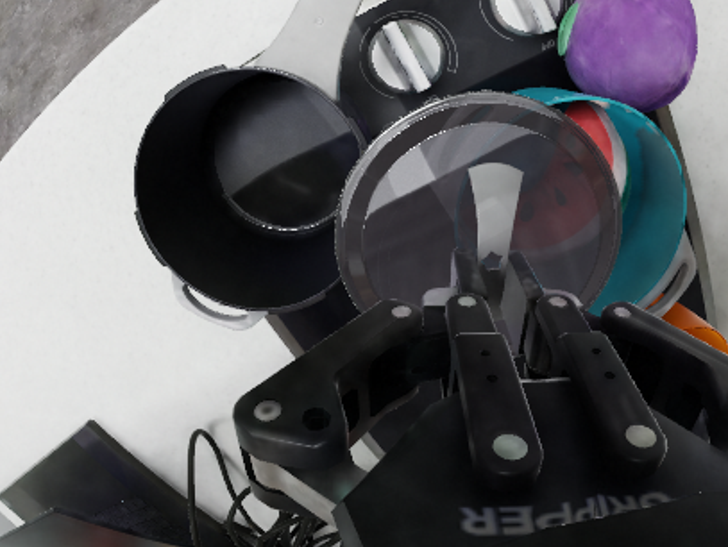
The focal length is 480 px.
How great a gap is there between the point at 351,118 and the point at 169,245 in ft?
0.372

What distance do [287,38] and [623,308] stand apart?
15.9cm

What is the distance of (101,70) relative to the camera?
0.260 meters

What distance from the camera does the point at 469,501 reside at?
71 mm

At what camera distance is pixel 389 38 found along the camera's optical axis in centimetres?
22.0

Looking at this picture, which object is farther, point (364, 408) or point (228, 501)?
point (228, 501)

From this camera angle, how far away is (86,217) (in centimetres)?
30.8

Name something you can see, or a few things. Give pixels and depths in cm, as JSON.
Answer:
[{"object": "hob knob", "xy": [521, 11], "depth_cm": 21.7}, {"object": "black pot", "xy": [254, 240], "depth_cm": 28.2}, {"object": "purple plush toy", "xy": [641, 16], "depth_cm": 16.9}]

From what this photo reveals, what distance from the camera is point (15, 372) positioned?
0.393 metres

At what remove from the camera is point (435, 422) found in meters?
0.091

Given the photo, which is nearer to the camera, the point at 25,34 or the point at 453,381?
the point at 453,381

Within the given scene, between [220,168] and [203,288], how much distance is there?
86 mm

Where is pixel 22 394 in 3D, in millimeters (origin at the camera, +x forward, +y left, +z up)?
(406, 366, -129)

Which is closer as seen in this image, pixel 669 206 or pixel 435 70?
pixel 669 206

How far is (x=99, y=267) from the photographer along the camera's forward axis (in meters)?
0.326

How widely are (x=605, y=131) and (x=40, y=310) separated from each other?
44.2 centimetres

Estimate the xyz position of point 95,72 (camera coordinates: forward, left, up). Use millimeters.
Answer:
(261, 179, 131)

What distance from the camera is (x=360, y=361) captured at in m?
0.106
